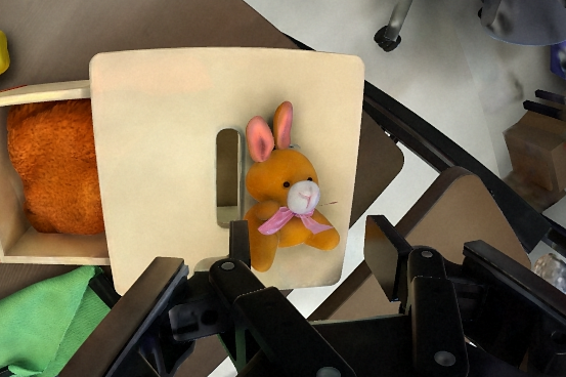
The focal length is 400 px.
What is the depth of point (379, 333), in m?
0.091
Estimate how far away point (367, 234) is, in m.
0.163
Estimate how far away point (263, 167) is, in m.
0.200
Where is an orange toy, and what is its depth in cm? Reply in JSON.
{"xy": [285, 199], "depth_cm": 19.6}
